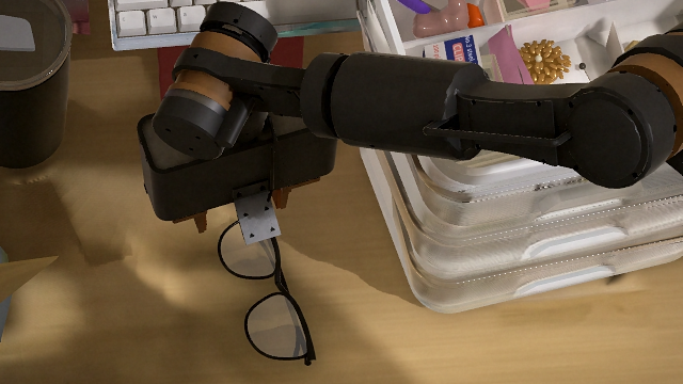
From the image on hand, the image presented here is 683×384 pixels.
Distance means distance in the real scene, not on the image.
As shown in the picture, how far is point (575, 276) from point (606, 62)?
0.205 meters

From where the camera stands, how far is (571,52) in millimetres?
2039

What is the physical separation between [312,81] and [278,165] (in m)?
0.251

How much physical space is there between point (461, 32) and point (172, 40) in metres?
0.245

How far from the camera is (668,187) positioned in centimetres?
207.1

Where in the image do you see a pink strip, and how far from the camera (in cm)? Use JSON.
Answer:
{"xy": [508, 62], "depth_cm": 198.9}

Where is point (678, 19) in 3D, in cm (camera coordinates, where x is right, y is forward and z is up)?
(25.4, 205.5, 13.0)

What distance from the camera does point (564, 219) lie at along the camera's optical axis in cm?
206.1

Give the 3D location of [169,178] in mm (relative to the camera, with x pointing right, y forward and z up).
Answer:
(-123, 1940, 9)

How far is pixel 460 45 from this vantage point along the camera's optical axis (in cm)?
196.9

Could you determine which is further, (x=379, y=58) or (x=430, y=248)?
(x=430, y=248)

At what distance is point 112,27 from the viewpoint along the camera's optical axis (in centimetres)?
209.8

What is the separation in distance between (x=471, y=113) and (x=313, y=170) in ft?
1.139

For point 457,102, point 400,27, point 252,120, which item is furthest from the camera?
point 400,27

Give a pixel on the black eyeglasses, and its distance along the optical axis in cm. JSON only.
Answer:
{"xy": [249, 267], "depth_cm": 215.7}

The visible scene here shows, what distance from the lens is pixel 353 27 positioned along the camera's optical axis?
2.113 meters

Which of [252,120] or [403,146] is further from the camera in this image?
[252,120]

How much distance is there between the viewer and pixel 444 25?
2.002 metres

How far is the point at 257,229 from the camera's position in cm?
200.6
